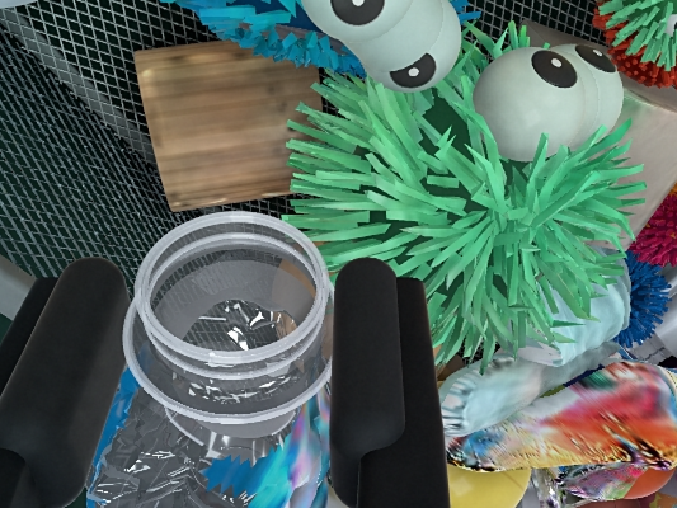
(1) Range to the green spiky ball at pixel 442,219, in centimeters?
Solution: 17.3 cm
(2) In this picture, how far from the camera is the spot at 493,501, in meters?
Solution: 0.270 m
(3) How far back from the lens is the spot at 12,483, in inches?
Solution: 3.2 in
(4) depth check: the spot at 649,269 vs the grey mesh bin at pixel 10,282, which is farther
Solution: the spot at 649,269
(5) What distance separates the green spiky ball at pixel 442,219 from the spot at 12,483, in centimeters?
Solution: 11.4 cm
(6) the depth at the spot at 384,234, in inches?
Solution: 7.1 in
